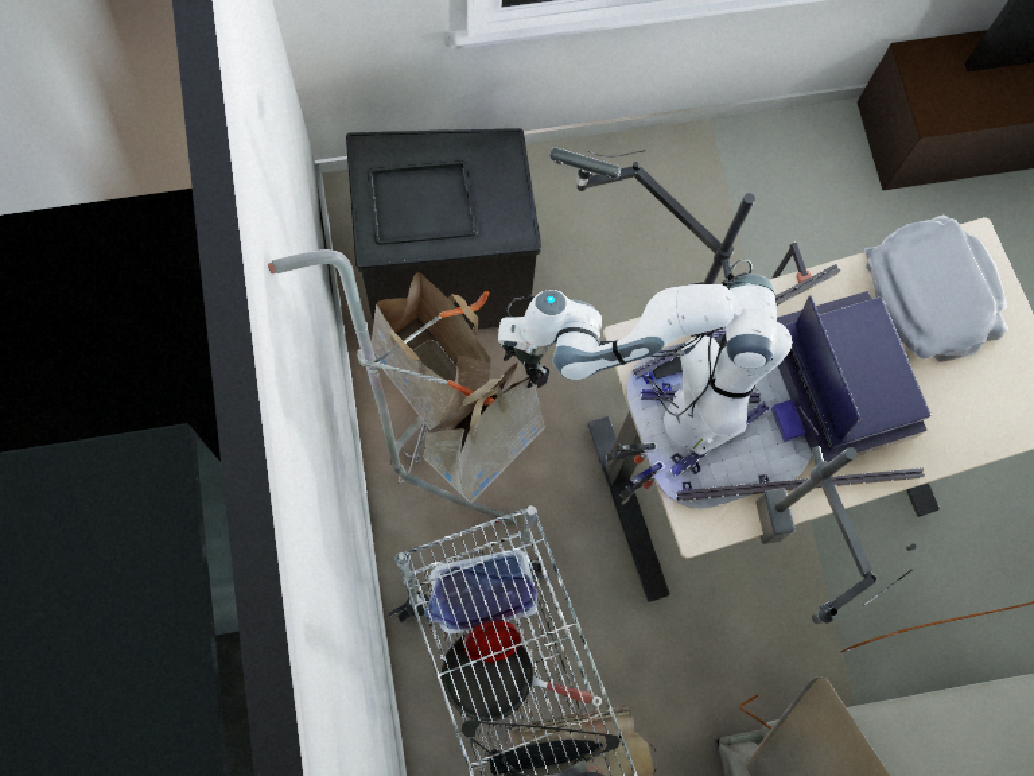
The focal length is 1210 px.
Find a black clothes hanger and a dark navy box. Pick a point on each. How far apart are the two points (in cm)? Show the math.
Black clothes hanger: at (614, 740), depth ≈ 311.5 cm
Dark navy box: at (866, 348), depth ≈ 329.0 cm
Offset across the image ≈ 123.2 cm
Depth offset = 329.0 - 311.5 = 17.5 cm
Total distance = sqrt(offset across the image^2 + depth offset^2) = sqrt(123.2^2 + 17.5^2) = 124.4 cm
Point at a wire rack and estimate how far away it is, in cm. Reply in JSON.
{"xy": [415, 600], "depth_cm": 390.5}
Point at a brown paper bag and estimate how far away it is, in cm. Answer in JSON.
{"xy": [467, 450], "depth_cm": 302.6}
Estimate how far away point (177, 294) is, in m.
4.513
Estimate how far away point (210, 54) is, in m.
2.046
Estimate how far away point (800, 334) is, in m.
3.275
